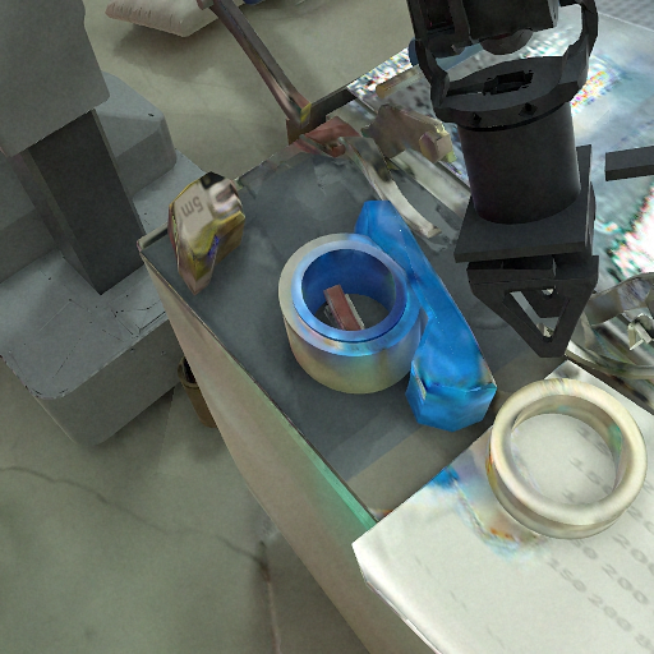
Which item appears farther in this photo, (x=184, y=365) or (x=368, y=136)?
(x=184, y=365)

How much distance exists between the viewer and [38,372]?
3.819 ft

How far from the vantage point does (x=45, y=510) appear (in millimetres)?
1291

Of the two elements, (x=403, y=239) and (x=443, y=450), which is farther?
(x=403, y=239)

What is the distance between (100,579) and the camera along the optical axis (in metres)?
1.220

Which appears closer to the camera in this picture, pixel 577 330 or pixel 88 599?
pixel 577 330

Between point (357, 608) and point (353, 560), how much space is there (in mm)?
236

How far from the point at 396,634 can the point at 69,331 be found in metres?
0.788

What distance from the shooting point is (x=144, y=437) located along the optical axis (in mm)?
1359

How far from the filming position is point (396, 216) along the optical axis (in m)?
0.539

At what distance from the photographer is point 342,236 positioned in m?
0.537

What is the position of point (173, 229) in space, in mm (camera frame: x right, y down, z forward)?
(-127, -80, 590)

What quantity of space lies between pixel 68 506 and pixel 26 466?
0.123 metres

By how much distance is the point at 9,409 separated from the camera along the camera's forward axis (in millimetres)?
1406

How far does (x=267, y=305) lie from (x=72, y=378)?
69.9 cm

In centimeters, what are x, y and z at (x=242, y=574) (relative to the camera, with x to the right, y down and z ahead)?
(-14.4, 41.8, 121.2)

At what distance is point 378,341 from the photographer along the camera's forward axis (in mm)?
486

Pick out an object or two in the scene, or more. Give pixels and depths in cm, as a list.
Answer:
- tape measure (206, 216): 57.0 cm
- blue tape dispenser (419, 321): 51.0 cm
- reddish-pink block (332, 300): 53.6 cm
- cream tape roll (623, 429): 45.8 cm
